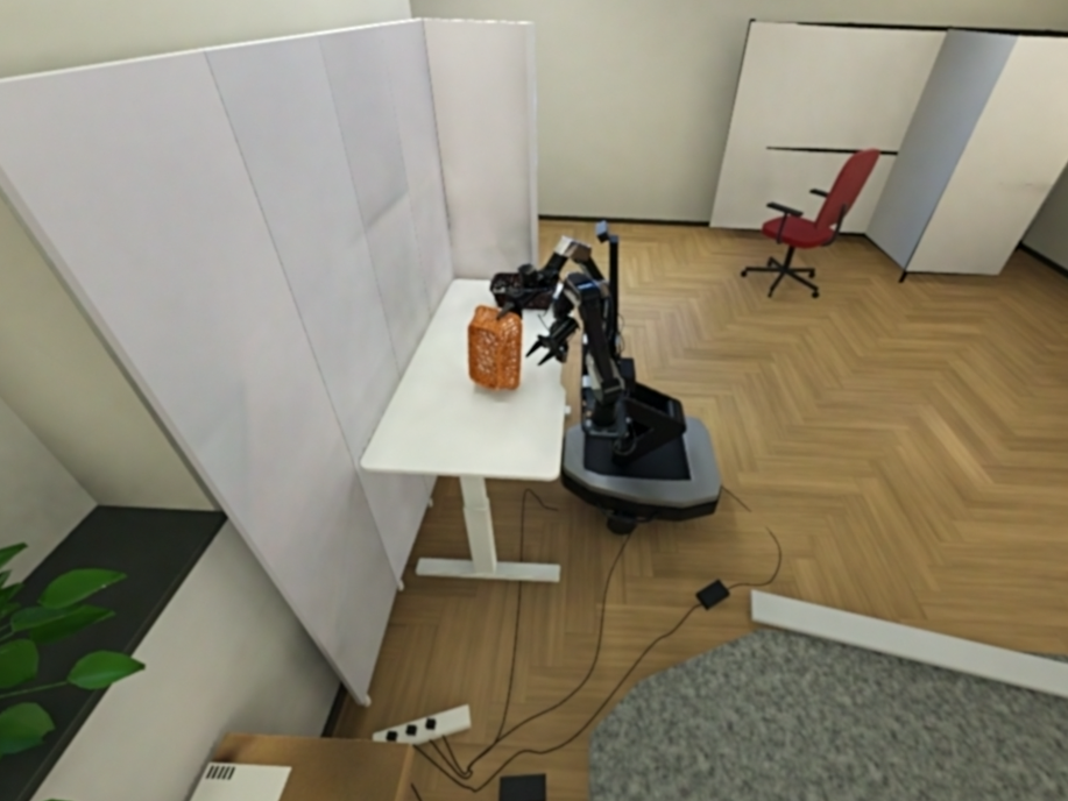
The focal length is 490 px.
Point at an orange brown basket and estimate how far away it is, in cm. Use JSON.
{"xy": [479, 323], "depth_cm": 160.4}
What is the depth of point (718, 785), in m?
1.482
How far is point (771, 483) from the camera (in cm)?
241.3
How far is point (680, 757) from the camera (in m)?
1.534
